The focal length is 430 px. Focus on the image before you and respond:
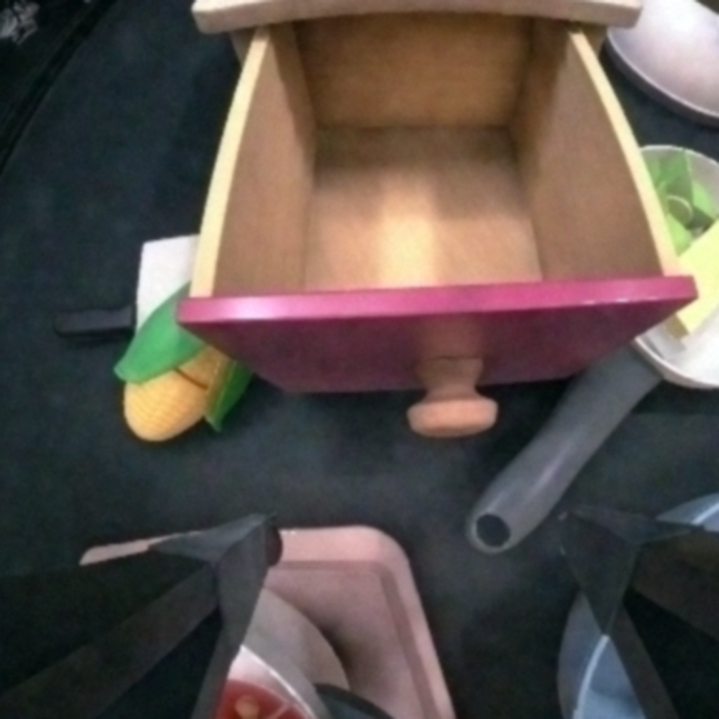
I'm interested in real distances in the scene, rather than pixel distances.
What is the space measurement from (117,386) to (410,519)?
14.5 cm

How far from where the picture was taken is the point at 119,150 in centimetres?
22.5

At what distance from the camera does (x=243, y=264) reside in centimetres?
10.3

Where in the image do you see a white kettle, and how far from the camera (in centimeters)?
(709, 85), 15.6 centimeters

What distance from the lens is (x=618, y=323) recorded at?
0.085 metres

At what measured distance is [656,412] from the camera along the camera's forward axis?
0.157 m

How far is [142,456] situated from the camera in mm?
178

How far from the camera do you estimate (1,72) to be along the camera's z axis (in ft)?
0.972

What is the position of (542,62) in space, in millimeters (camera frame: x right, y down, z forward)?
(68, -109, 122)

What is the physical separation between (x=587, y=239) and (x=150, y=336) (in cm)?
15.0

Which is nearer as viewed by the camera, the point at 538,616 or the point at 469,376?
the point at 469,376

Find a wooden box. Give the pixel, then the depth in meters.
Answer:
(370, 216), 0.175 meters

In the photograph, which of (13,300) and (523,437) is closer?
(523,437)

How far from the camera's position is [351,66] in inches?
5.91

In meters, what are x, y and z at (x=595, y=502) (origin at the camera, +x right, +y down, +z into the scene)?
(0.094, 0.063, 0.153)

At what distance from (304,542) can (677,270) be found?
14.4cm

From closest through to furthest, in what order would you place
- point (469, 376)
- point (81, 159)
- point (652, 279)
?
point (652, 279)
point (469, 376)
point (81, 159)

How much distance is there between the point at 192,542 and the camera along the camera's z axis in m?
0.067

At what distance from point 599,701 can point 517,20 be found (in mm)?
282
